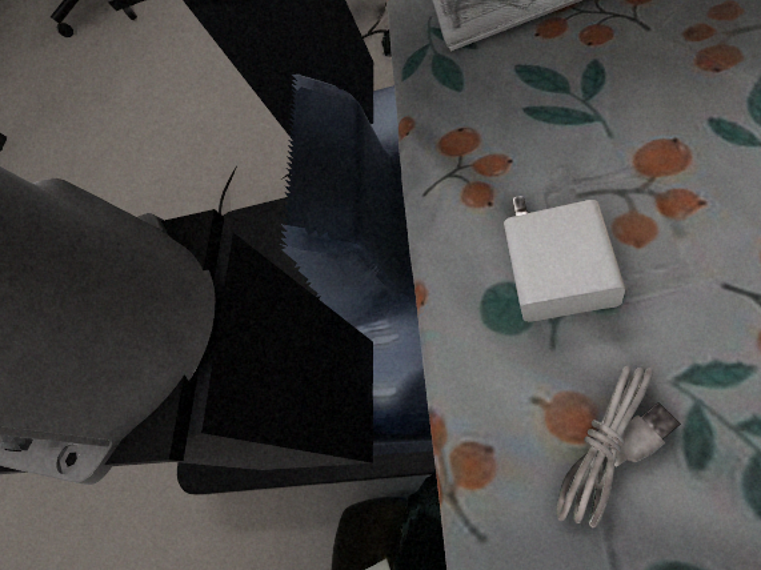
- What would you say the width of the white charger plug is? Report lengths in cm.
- A grasp on the white charger plug requires a jaw opening of about 5 centimetres.
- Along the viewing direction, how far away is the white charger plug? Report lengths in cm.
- Looking through the camera, the white charger plug is about 23 centimetres away.
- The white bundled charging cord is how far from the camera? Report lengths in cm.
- The white bundled charging cord lies at roughly 21 centimetres from the camera.
